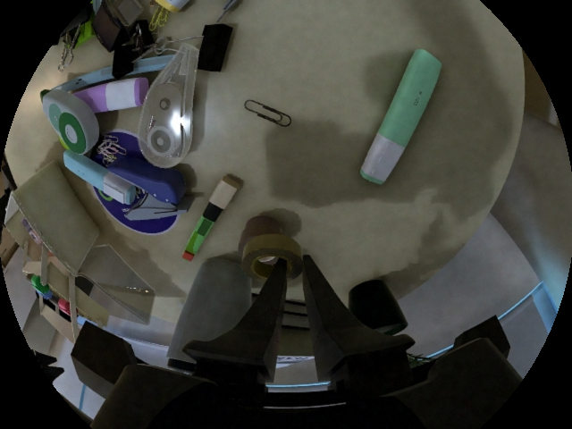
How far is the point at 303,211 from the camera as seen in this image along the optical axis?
0.595 ft

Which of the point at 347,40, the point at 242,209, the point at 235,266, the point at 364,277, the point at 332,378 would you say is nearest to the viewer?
the point at 332,378

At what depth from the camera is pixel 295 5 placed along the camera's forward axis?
0.075m

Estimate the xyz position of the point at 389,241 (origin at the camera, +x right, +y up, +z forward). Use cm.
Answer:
(12.1, -3.2, 21.1)

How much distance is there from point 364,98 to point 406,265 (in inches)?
9.32

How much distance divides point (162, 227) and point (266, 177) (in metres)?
0.137

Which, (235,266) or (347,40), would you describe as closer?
(347,40)

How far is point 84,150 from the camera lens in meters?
0.100

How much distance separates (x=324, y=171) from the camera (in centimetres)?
15.5

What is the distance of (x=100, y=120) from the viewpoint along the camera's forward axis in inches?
4.36

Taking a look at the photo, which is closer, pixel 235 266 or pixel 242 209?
pixel 242 209

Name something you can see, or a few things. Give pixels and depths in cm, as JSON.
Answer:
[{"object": "clear correction tape", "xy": [162, 120], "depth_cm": 10.5}, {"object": "tape roll", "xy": [294, 270], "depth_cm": 11.9}, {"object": "long blue cutter", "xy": [108, 76], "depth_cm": 8.3}, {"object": "binder clip", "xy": [145, 37], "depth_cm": 7.2}, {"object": "container", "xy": [94, 290], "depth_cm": 31.5}]

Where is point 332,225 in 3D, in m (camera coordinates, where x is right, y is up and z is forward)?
(0.045, -0.011, 0.193)

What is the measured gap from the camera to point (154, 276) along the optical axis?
268mm

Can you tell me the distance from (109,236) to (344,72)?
33.8 cm

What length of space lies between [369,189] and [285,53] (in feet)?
0.425

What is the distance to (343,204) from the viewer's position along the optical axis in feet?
0.578

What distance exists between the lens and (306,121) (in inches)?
5.10
